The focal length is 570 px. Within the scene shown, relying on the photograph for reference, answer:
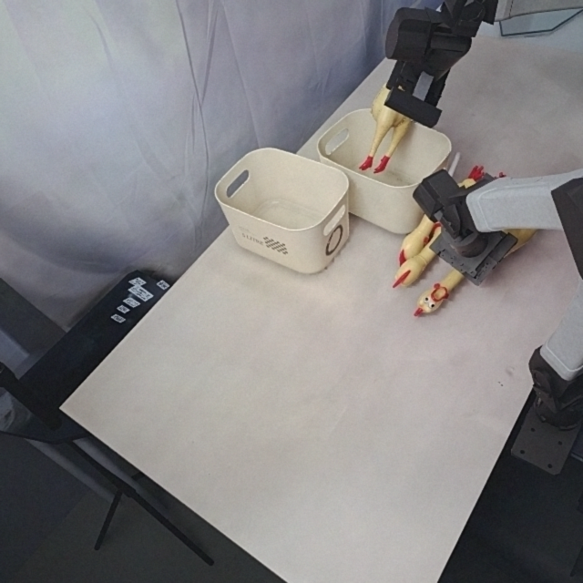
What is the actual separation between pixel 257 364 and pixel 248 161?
0.428 meters

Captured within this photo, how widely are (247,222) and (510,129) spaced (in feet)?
2.195

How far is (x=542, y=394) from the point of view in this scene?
801mm

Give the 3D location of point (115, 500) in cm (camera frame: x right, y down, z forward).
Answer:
(-44.7, 53.0, 144.0)

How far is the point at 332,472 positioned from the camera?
0.892m

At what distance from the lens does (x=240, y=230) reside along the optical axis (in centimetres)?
114.0

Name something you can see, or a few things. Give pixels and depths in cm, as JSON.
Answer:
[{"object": "yellow rubber chicken", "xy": [447, 283], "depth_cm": 102.3}]

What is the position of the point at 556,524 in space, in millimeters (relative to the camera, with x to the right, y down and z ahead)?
(583, 513, 1251)

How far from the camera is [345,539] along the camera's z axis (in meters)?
0.830

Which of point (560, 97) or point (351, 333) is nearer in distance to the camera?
point (351, 333)

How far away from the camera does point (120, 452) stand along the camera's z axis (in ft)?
3.183

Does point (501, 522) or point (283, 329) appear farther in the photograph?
point (501, 522)

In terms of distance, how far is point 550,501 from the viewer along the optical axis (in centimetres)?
128.1

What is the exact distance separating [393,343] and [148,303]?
602 mm

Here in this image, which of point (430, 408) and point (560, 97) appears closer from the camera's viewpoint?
point (430, 408)

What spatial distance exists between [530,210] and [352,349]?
0.446 meters

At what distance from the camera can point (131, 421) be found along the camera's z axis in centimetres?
100.3

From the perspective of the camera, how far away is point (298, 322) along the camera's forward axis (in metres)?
1.073
